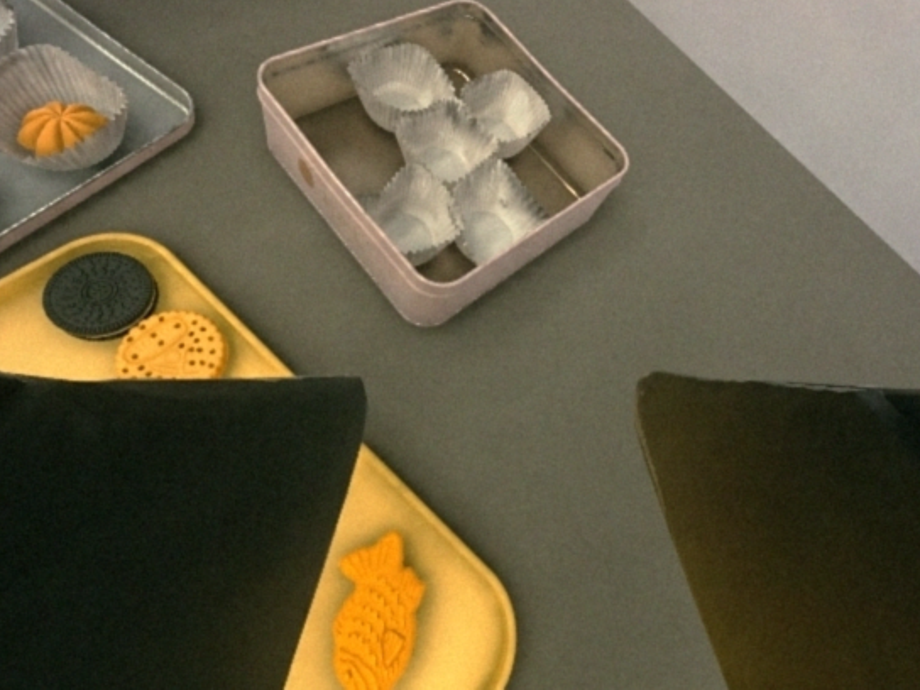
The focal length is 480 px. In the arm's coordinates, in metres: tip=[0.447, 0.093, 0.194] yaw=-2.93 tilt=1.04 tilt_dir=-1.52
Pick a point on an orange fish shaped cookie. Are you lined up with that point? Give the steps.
Orange fish shaped cookie: at (362, 623)
Spot straight below the gripper: (403, 463)
Gap right in the image ≈ -0.014 m
Gap up in the image ≈ -0.069 m
Image right, in the arm's axes = (cos(yaw), sin(yaw)) = (cos(-2.93), sin(-2.93)) = (-0.978, -0.210)
Image up, in the arm's axes = (-sin(yaw), cos(yaw)) = (0.210, -0.978)
Move = gap right * image right + gap up * image up = -0.014 * (-0.978, -0.210) + (-0.069) * (0.210, -0.978) = (-0.001, 0.070) m
Goal = tip + move = (0.447, 0.093) + (-0.001, 0.070) = (0.446, 0.163) m
Length of the move = sqrt((-0.001)^2 + 0.070^2) = 0.070 m
Lined up (within 0.02 m)? 0.070 >= 0.02, so no
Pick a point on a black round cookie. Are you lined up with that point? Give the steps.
Black round cookie: at (78, 303)
Spot straight below the gripper: (403, 463)
Gap right in the image ≈ -0.167 m
Gap up in the image ≈ 0.069 m
Image right, in the arm's axes = (cos(yaw), sin(yaw)) = (cos(-2.93), sin(-2.93)) = (-0.978, -0.210)
Image up, in the arm's axes = (-sin(yaw), cos(yaw)) = (0.210, -0.978)
Move = gap right * image right + gap up * image up = -0.167 * (-0.978, -0.210) + 0.069 * (0.210, -0.978) = (0.178, -0.032) m
Goal = tip + move = (0.447, 0.093) + (0.178, -0.032) = (0.625, 0.061) m
Length of the move = sqrt(0.178^2 + (-0.032)^2) = 0.181 m
Lined up (within 0.02 m)? 0.181 >= 0.02, so no
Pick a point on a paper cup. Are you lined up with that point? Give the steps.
Paper cup: at (70, 78)
Spot straight below the gripper: (403, 463)
Gap right in the image ≈ -0.215 m
Gap up in the image ≈ 0.207 m
Image right, in the arm's axes = (cos(yaw), sin(yaw)) = (cos(-2.93), sin(-2.93)) = (-0.978, -0.210)
Image up, in the arm's axes = (-sin(yaw), cos(yaw)) = (0.210, -0.978)
Move = gap right * image right + gap up * image up = -0.215 * (-0.978, -0.210) + 0.207 * (0.210, -0.978) = (0.254, -0.157) m
Goal = tip + move = (0.447, 0.093) + (0.254, -0.157) = (0.701, -0.064) m
Length of the move = sqrt(0.254^2 + (-0.157)^2) = 0.299 m
Lined up (within 0.02 m)? 0.299 >= 0.02, so no
